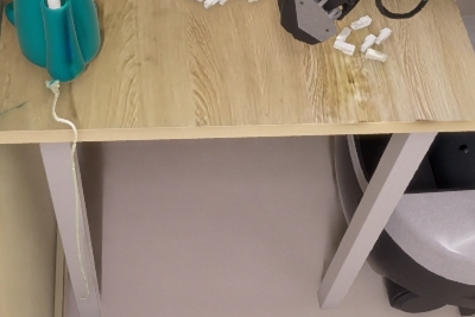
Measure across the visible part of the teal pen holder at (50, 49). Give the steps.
Real size ≈ 9.8 cm
Edge pixels: (16, 33), (94, 0)
Size in the image = √((94 - 16)² + (33 - 0)²) = 85 px
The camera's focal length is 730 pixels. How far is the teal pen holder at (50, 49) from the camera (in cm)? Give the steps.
Depth = focal length · real size / size in the image = 730 · 9.8 / 85 = 84.2 cm
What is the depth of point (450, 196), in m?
1.297
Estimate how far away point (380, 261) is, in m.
1.416
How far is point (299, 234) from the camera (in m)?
1.609
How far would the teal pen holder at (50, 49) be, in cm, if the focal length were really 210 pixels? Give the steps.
Depth = focal length · real size / size in the image = 210 · 9.8 / 85 = 24.2 cm
